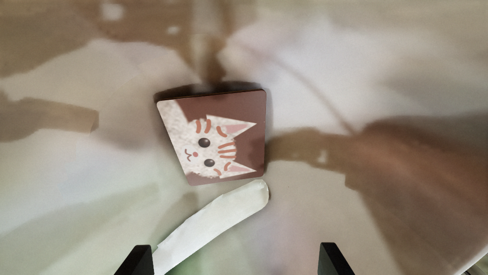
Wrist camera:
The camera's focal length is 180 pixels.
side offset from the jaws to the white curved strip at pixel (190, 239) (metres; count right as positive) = -0.049
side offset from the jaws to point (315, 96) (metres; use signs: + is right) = 0.055
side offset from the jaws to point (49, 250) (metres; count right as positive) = -0.129
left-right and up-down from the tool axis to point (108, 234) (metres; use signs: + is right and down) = [-0.112, 0.033]
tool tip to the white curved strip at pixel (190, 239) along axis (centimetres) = 6.3
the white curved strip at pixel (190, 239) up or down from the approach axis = down
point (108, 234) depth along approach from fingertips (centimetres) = 4.3
